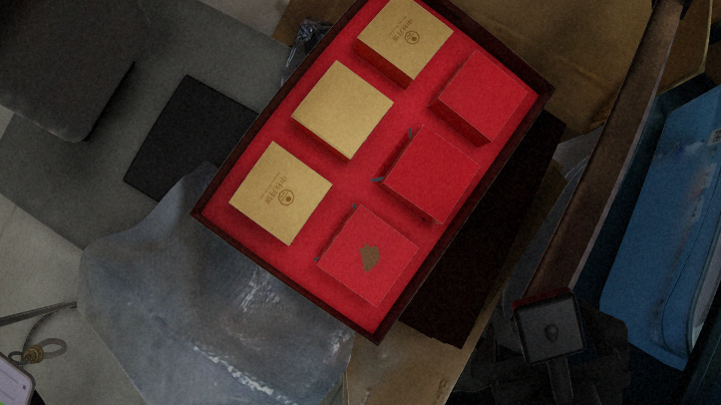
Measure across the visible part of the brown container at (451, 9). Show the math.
Real size ~ 27.1 cm
Opposite edges: (284, 83), (470, 213)
Apparent size = sqrt((470 - 284)**2 + (213 - 83)**2) = 227 px
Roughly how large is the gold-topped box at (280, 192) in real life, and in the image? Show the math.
Real size ~ 8.0 cm
Opposite edges: (258, 224), (302, 162)
Apparent size = sqrt((302 - 258)**2 + (224 - 162)**2) = 76 px
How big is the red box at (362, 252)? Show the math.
Real size ~ 8.1 cm
Opposite edges: (336, 233), (397, 277)
Apparent size = sqrt((397 - 336)**2 + (277 - 233)**2) = 75 px
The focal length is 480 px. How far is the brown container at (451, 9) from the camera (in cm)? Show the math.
Depth = focal length * real size / apparent size = 480 * 27.1 / 227 = 57.3 cm
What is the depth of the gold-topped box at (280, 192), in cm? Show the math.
Depth = focal length * real size / apparent size = 480 * 8.0 / 76 = 50.5 cm
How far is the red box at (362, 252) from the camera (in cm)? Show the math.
Depth = focal length * real size / apparent size = 480 * 8.1 / 75 = 51.8 cm
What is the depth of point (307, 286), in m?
0.548
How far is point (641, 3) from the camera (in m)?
0.618
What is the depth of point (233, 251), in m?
0.656
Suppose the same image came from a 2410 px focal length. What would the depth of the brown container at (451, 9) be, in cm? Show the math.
Depth = focal length * real size / apparent size = 2410 * 27.1 / 227 = 287.7 cm
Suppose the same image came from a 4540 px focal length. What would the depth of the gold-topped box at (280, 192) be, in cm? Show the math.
Depth = focal length * real size / apparent size = 4540 * 8.0 / 76 = 477.9 cm
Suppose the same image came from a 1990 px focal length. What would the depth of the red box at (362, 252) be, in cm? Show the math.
Depth = focal length * real size / apparent size = 1990 * 8.1 / 75 = 214.9 cm
